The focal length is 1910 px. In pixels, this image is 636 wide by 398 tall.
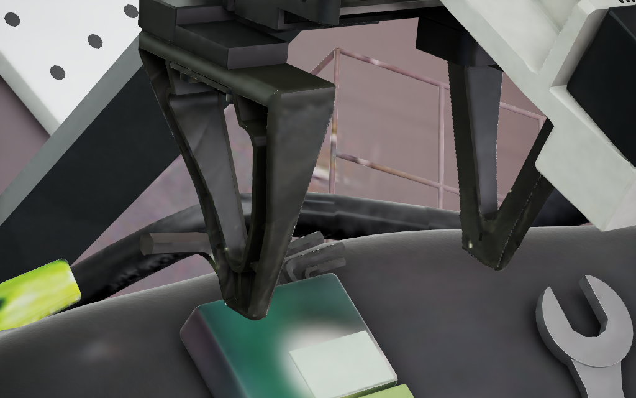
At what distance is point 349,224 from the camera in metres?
0.815

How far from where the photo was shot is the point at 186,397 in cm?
55.5

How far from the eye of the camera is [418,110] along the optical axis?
1.779 m

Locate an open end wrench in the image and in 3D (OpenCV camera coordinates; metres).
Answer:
(567,345), at (0.081, 0.047, 0.619)

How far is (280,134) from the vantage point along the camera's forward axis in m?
0.465

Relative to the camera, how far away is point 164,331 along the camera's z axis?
571mm

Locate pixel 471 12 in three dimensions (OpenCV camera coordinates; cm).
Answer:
(3.7, -4.5, 45.8)

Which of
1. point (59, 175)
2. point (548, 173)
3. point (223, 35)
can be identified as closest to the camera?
point (548, 173)

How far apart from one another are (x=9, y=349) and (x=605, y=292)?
7.99 inches

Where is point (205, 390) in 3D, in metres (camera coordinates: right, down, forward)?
(-0.033, 0.056, 0.559)

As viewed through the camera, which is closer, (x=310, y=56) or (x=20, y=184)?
(x=20, y=184)

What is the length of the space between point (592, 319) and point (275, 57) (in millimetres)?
204

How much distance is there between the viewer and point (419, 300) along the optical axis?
61.9 cm

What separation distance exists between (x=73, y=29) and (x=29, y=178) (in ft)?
1.895

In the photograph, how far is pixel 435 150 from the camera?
5.795 ft

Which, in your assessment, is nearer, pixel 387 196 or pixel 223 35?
pixel 223 35

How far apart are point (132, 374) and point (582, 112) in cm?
17.3

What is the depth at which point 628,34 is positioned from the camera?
0.429m
